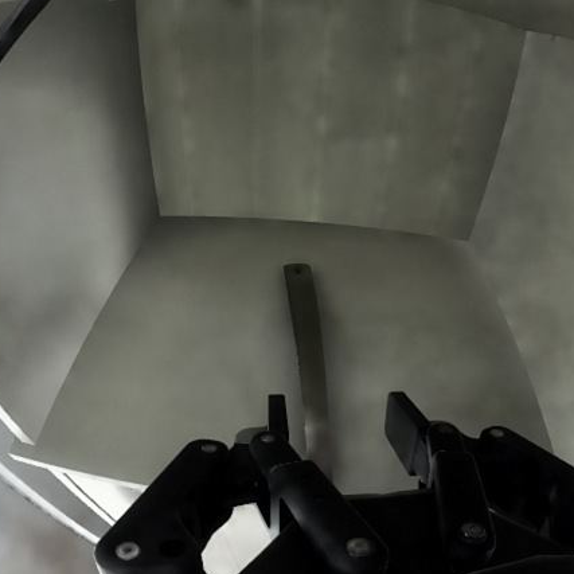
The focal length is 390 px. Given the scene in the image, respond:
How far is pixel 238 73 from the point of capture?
0.313 meters

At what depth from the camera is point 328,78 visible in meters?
0.312

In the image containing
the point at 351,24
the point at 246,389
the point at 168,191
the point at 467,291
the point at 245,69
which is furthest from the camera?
the point at 168,191

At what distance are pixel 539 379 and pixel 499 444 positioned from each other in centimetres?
17.7

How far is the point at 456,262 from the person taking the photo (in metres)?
0.366

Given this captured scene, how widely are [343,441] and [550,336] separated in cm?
17.1

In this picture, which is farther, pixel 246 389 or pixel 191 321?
pixel 191 321

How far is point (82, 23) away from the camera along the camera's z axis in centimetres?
20.3

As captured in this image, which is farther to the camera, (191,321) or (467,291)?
(467,291)

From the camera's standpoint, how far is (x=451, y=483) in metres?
0.081

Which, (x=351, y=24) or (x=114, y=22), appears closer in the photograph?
(x=114, y=22)

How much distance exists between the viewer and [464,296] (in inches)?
12.78

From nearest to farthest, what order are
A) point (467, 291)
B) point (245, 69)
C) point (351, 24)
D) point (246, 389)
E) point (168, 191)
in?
point (246, 389) < point (351, 24) < point (245, 69) < point (467, 291) < point (168, 191)

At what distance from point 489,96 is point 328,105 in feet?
0.502

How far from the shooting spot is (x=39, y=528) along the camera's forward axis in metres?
0.383

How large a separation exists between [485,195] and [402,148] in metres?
0.102

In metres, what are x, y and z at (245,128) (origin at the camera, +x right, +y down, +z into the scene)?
(-0.039, -0.152, 0.347)

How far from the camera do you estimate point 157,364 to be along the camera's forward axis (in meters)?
0.251

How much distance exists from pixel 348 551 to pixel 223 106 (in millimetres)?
359

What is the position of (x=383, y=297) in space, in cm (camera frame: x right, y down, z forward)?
(8.1, 0.8, 31.6)

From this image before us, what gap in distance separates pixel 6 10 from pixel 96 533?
2.333ft

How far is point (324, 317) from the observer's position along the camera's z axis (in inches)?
11.55

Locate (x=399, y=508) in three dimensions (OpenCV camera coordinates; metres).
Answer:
(0.029, 0.054, 0.081)
